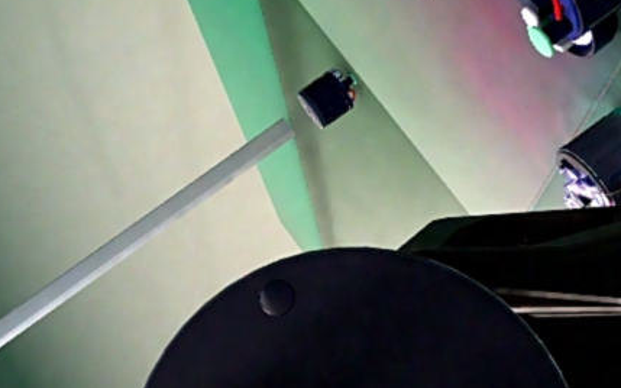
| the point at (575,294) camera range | 16.9 cm. |
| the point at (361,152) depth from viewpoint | 164.3 cm. |
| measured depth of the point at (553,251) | 16.8 cm. |
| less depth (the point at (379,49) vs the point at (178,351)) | The point at (178,351). |
